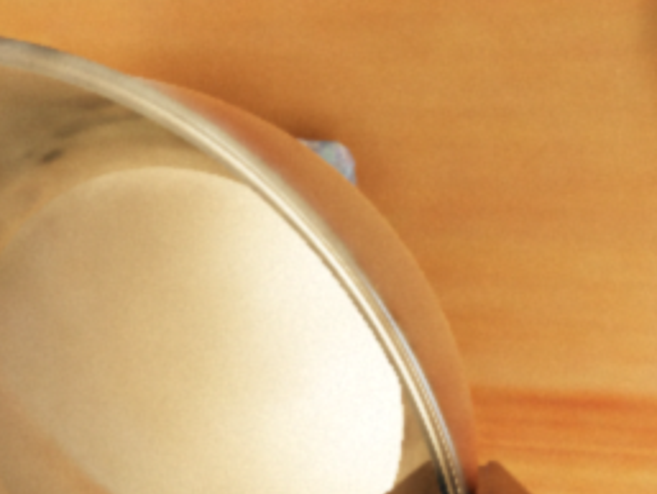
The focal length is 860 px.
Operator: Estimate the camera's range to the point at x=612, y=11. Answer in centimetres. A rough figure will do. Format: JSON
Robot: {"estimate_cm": 16}
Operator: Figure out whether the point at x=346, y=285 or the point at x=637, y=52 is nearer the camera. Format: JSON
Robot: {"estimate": "point at x=346, y=285"}
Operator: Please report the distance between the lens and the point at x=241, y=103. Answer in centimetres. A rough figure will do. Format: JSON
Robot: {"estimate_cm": 19}
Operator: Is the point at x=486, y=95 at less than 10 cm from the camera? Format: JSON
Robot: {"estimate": false}
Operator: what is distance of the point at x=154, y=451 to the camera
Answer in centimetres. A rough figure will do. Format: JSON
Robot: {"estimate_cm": 15}
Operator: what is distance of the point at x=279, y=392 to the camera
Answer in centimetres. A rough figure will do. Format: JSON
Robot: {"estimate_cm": 14}
